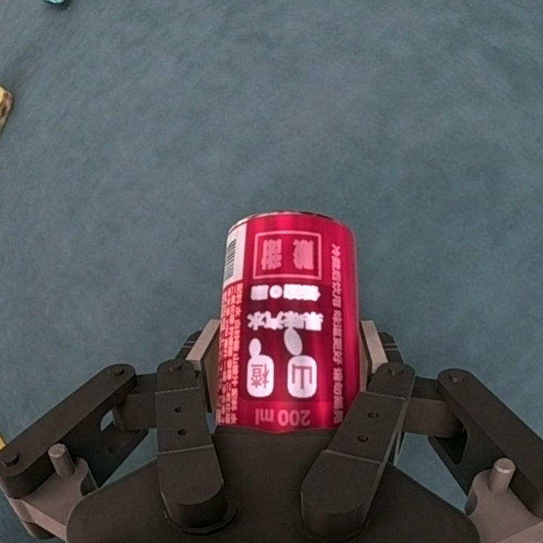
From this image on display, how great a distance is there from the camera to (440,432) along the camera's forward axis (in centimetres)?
10.5

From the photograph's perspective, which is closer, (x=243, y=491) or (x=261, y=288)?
(x=243, y=491)

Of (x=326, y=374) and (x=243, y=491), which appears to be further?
(x=326, y=374)

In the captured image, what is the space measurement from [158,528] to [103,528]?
11 mm

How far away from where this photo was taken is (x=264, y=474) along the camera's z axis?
77 mm

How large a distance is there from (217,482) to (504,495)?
63 mm

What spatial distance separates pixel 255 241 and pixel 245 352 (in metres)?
0.04

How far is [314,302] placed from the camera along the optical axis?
127 millimetres

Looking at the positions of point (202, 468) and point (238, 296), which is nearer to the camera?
point (202, 468)

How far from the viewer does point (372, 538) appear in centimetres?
5.8

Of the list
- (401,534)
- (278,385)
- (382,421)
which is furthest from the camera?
(278,385)

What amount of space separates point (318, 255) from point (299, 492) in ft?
0.27

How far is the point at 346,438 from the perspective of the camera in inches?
3.08

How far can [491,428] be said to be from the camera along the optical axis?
80 mm

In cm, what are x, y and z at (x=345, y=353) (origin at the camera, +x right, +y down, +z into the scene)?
(2.5, 2.8, 12.7)

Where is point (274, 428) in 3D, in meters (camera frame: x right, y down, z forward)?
(0.000, 0.048, 0.113)

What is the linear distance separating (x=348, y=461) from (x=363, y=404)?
23 mm

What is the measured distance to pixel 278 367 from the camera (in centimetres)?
11.9

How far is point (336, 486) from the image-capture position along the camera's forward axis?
62 millimetres

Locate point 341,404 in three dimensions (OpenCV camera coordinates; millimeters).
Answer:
(22, 43, 120)

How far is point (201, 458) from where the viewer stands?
0.07 meters

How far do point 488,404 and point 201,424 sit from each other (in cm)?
7.4

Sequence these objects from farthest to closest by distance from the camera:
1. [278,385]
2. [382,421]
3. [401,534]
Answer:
[278,385] → [382,421] → [401,534]
